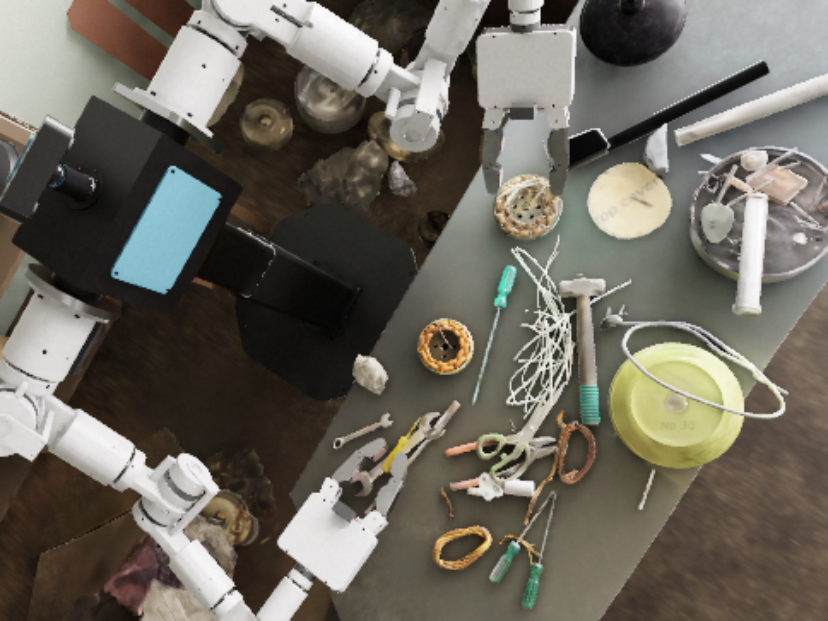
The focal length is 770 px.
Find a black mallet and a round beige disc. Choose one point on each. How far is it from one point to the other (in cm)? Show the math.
Black mallet: pixel (591, 139), depth ≈ 148.0 cm
Round beige disc: pixel (628, 195), depth ≈ 148.2 cm
Offset across the image ≈ 13.1 cm
Depth offset = 148.2 − 148.0 = 0.2 cm
Total distance = √(offset across the image² + depth offset²) = √(13.1² + 0.2²) = 13.1 cm
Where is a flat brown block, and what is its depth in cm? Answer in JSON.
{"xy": [782, 190], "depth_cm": 133.3}
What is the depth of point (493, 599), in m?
1.46
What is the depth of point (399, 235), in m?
2.45
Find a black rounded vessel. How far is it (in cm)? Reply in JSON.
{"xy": [625, 31], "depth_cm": 144.5}
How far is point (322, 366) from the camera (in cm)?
220.5
